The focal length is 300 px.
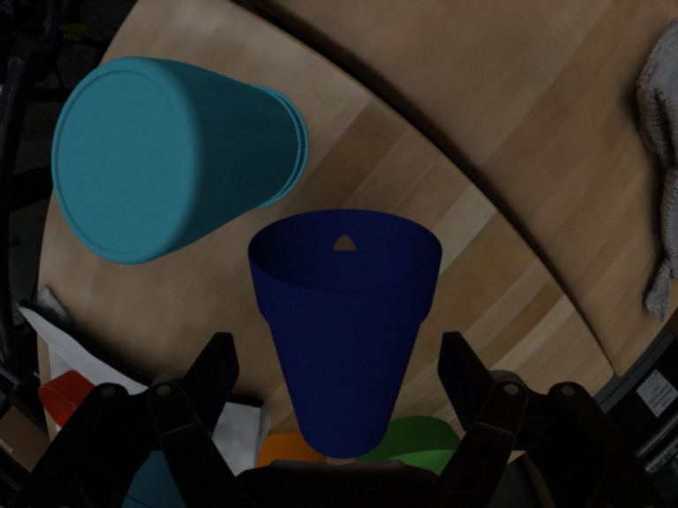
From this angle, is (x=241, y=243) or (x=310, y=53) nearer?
(x=310, y=53)

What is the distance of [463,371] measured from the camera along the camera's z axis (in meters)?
0.09

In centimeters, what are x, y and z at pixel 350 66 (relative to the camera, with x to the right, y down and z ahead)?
(0.7, -12.3, 17.2)

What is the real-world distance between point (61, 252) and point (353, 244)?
258mm

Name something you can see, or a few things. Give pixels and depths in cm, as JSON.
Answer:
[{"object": "dark blue cup", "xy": [372, 318], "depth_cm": 10.4}, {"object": "white cloth", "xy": [101, 368], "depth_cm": 21.1}]

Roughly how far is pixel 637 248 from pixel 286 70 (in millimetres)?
325

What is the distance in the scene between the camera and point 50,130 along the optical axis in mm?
1036

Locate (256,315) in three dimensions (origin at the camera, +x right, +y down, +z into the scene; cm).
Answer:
(-5.8, 4.3, 20.4)

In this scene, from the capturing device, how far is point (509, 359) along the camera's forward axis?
220mm

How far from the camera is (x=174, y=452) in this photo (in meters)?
0.05

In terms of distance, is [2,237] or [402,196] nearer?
[402,196]

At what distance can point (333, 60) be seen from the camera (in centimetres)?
21.9

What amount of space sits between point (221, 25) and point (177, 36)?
0.100 feet

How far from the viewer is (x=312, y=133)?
161 millimetres

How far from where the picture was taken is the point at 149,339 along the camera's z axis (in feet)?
0.71

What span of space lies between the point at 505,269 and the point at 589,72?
0.540 feet

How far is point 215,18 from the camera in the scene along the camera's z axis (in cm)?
13.3
